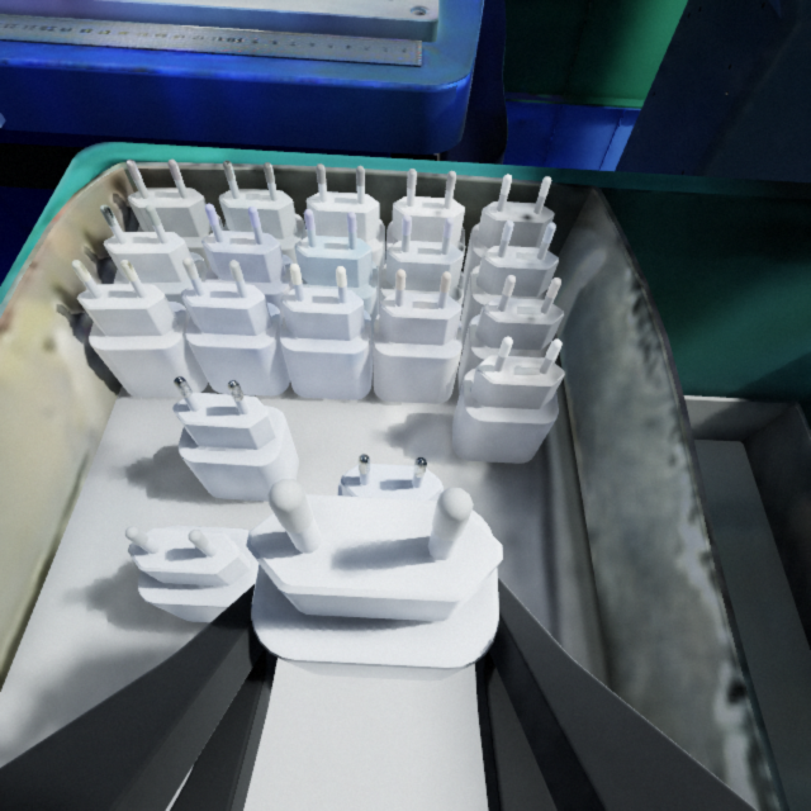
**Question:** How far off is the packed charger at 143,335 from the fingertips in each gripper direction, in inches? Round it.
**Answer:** left: 4, up: 1 and forward: 5

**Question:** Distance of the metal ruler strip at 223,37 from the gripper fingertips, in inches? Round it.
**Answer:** 12

